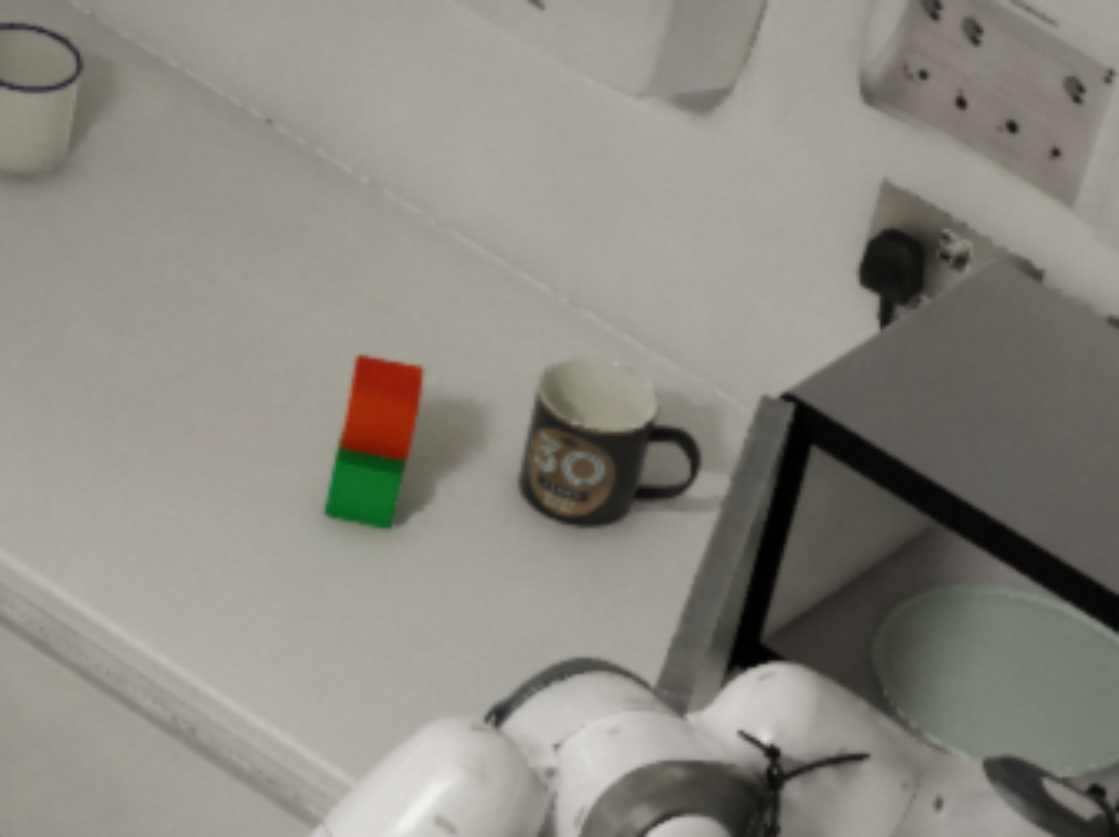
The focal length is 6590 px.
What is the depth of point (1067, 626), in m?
4.740
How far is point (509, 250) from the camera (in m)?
5.046
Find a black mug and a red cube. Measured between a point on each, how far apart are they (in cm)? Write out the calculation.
Black mug: pixel (592, 430), depth ≈ 475.1 cm
Red cube: pixel (370, 423), depth ≈ 472.3 cm
Gap in the image plane ≈ 15.9 cm
Depth gap = 475.1 − 472.3 = 2.8 cm
Straight-line distance = √(gap in the image plane² + depth gap²) = √(15.9² + 2.8²) = 16.1 cm
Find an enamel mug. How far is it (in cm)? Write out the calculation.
Location: (8, 78)
Edge pixels: (7, 171), (29, 27)
Span in pixels = √((29 − 7)² + (171 − 27)²) = 146 px
Physical span ≈ 11.7 cm
Depth = focal length × physical span ÷ span in pixels = 6590 × 11.7 ÷ 146 = 528.1 cm
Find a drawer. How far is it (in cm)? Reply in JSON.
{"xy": [34, 785], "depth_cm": 473.3}
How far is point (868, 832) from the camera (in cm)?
392.8
